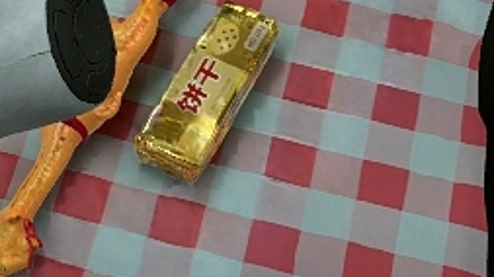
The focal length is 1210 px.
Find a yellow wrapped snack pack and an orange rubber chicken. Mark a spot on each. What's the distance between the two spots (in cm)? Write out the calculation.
Yellow wrapped snack pack: at (188, 119), depth ≈ 100.6 cm
Orange rubber chicken: at (8, 237), depth ≈ 94.1 cm
Difference in the image plane ≈ 16.1 cm
Depth difference = 100.6 − 94.1 = 6.5 cm
Straight-line distance = √(difference in the image plane² + depth difference²) = √(16.1² + 6.5²) = 17.4 cm
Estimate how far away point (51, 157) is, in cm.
98.4
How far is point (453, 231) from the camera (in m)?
1.027
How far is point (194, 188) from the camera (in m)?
1.021
